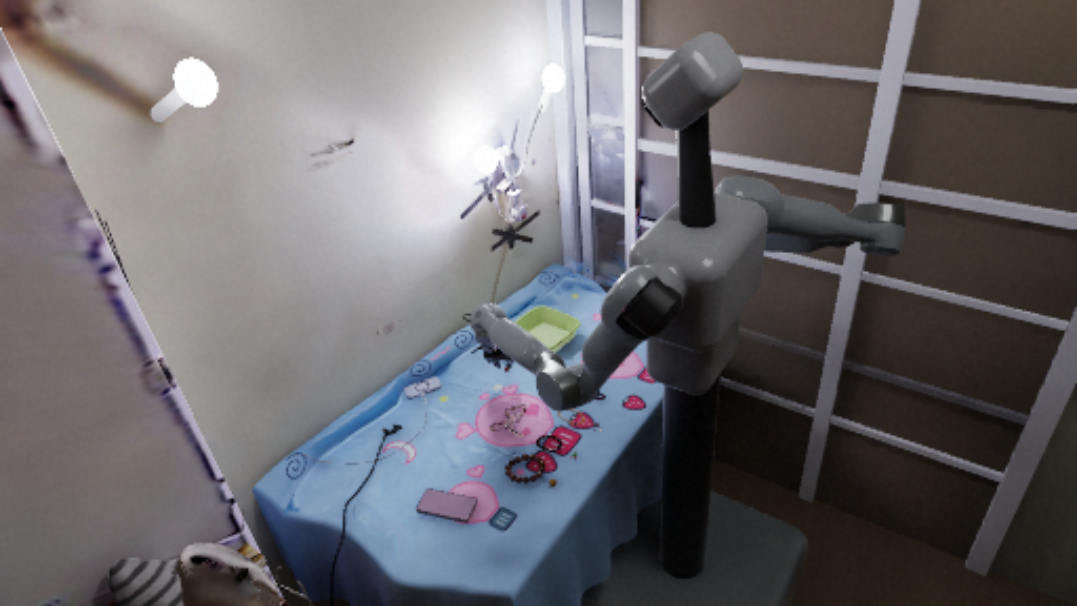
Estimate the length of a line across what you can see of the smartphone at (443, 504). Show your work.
Physical size ≈ 14.1 cm
Edge pixels: (420, 500), (474, 511)
Size in the image = sqrt((474 - 420)^2 + (511 - 500)^2) = 55 px
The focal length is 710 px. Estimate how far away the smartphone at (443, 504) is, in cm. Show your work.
Depth = focal length * physical size / size in the image = 710 * 14.1 / 55 = 182.0 cm
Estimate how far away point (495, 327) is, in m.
1.77
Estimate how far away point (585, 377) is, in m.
1.53
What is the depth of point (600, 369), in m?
1.46
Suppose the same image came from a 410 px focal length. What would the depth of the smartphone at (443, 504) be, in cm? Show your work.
Depth = focal length * physical size / size in the image = 410 * 14.1 / 55 = 105.1 cm
